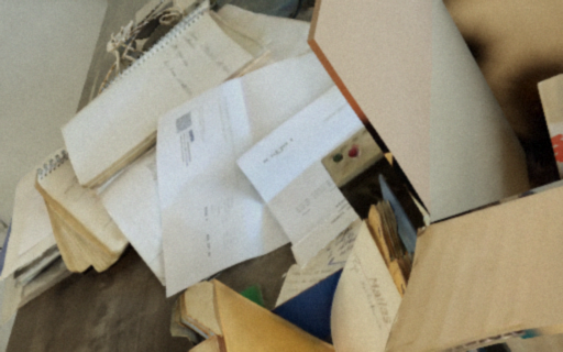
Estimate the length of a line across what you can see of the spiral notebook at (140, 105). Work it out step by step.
Real size ≈ 22.6 cm
Edges: (71, 162), (234, 29)
Size in pixels = √((234 − 71)² + (162 − 29)²) = 210 px
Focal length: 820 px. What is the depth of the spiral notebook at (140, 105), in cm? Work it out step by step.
Depth = focal length × real size / size in pixels = 820 × 22.6 / 210 = 88.2 cm
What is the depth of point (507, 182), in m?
0.500
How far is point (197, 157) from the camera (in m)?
0.763
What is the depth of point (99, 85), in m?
1.157
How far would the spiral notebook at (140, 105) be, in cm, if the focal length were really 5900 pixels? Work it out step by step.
Depth = focal length × real size / size in pixels = 5900 × 22.6 / 210 = 635.0 cm
